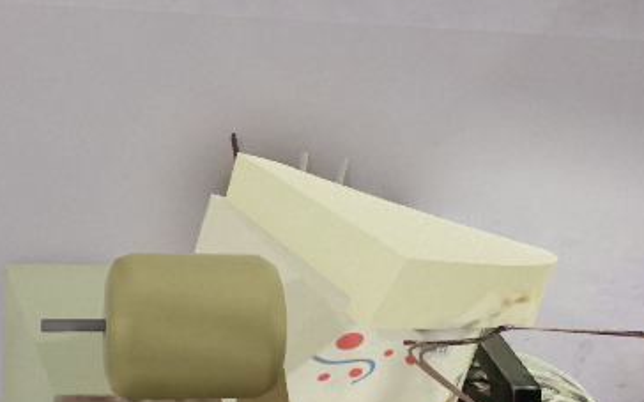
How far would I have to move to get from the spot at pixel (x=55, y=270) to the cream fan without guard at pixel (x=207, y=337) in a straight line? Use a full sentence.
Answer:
The real-world distance between the spot at pixel (x=55, y=270) and the cream fan without guard at pixel (x=207, y=337) is approximately 46.4 cm.
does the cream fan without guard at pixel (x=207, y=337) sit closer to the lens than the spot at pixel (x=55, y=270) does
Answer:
yes
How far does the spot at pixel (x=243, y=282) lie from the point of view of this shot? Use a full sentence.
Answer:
In this image, the depth of the spot at pixel (x=243, y=282) is roughly 62.5 cm.
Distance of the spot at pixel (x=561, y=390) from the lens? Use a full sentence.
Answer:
The image puts the spot at pixel (x=561, y=390) at a depth of 104.3 cm.
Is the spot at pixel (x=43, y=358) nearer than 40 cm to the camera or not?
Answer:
no
